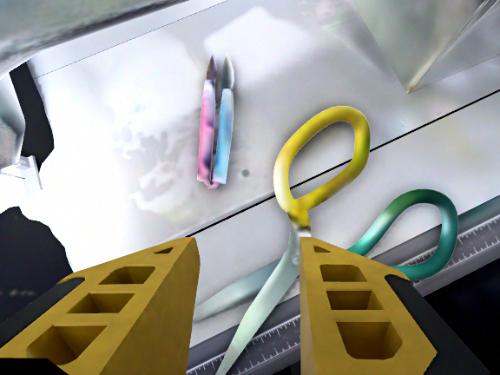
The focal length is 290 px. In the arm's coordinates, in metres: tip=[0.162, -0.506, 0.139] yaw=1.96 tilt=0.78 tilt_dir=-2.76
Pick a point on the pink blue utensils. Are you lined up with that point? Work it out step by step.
Pink blue utensils: at (207, 146)
Going straight down, the gripper lands at: (264, 241)
Gap right in the image ≈ -0.044 m
Gap up in the image ≈ 0.073 m
Image right, in the arm's axes = (cos(yaw), sin(yaw)) = (cos(1.96), sin(1.96)) = (-0.379, 0.925)
Image up, in the arm's axes = (-sin(yaw), cos(yaw)) = (-0.925, -0.379)
Move = gap right · image right + gap up · image up = -0.044 · (-0.379, 0.925) + 0.073 · (-0.925, -0.379) = (-0.051, -0.068) m
New position = tip + move = (0.162, -0.506) + (-0.051, -0.068) = (0.111, -0.574) m
Length of the move = √((-0.051)² + (-0.068)²) = 0.085 m
Lined up (within 0.02 m)? 0.085 ≥ 0.02, so no
